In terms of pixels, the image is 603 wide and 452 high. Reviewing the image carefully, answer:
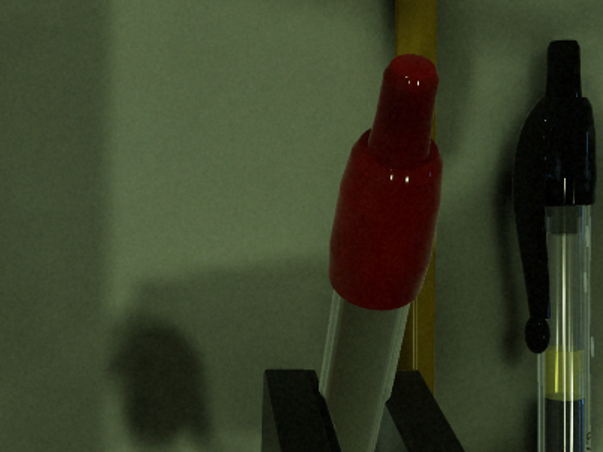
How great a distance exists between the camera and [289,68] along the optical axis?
215 millimetres

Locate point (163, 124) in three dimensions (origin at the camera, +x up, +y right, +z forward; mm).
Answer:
(17, -23, 208)

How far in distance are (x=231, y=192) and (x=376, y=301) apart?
75 millimetres

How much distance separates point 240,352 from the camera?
21.5cm

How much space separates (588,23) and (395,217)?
0.384 feet

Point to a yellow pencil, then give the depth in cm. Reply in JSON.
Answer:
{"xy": [416, 39], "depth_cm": 21.6}

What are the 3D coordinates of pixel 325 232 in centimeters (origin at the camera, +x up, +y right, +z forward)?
(-0.1, 0.4, 22.0)

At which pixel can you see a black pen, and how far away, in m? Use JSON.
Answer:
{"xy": [548, 163], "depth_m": 0.224}

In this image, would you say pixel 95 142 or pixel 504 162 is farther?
pixel 504 162

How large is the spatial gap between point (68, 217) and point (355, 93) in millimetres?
55

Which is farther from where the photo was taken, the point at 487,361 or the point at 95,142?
the point at 487,361

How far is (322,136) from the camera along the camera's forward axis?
21.8 cm

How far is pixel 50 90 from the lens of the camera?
20.0cm

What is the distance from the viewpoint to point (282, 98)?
0.706 ft

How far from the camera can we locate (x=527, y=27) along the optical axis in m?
0.232

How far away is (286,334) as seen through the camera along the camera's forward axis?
0.716 feet

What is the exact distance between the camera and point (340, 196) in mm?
138
